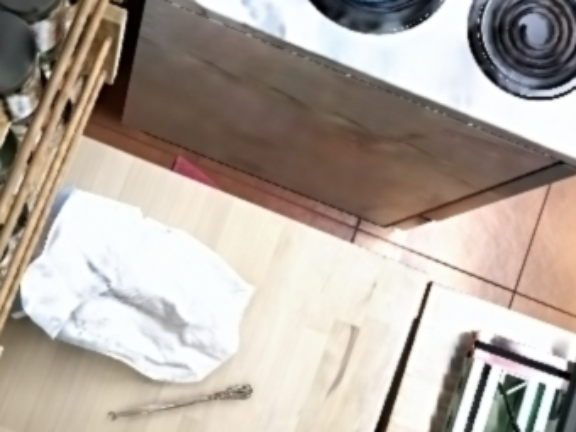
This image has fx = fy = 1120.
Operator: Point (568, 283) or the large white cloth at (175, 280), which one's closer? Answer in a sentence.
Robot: That's the large white cloth at (175, 280).
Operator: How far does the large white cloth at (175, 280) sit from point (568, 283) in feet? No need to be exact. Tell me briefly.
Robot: Approximately 5 ft.
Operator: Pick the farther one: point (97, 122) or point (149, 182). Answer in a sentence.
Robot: I'd go with point (97, 122).
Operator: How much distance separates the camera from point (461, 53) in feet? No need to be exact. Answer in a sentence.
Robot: I'd say 5 ft.
